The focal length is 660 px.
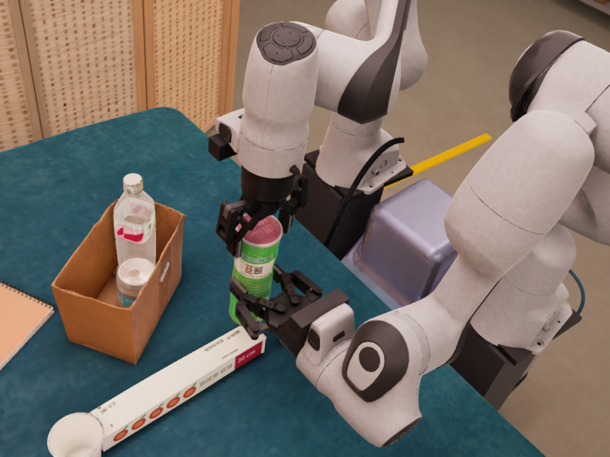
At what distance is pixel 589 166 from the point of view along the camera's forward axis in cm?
69.1

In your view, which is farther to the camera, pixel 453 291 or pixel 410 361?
pixel 453 291

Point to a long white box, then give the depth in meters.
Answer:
[126,404], 1.015 meters

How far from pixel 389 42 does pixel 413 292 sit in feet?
2.400

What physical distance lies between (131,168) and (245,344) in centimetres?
55.0

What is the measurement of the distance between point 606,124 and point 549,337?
0.659 metres

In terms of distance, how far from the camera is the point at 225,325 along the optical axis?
1.197m

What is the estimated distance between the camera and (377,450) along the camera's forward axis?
1.065 m

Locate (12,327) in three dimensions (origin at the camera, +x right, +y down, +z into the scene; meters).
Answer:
(-0.496, 0.168, 1.122)

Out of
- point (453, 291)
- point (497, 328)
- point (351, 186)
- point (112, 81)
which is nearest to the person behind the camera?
point (453, 291)

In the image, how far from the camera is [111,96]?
82.56 inches

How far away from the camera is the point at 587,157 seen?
0.683 meters

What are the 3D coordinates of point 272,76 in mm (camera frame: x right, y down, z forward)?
(-37, -172, 748)

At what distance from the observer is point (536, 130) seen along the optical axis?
0.684 meters

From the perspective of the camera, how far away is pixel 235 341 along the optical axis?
3.684 feet

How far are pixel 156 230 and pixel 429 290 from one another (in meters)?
0.599

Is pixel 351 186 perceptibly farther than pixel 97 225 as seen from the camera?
Yes

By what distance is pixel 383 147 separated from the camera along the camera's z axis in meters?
1.340
